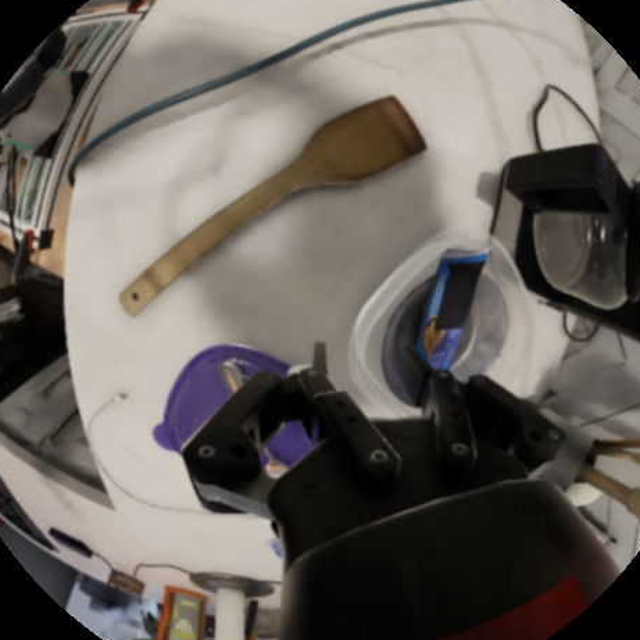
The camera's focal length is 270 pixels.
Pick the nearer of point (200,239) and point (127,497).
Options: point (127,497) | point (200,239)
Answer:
point (200,239)
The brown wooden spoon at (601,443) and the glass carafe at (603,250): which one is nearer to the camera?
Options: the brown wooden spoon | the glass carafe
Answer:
the glass carafe
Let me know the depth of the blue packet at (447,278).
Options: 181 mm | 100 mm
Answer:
181 mm
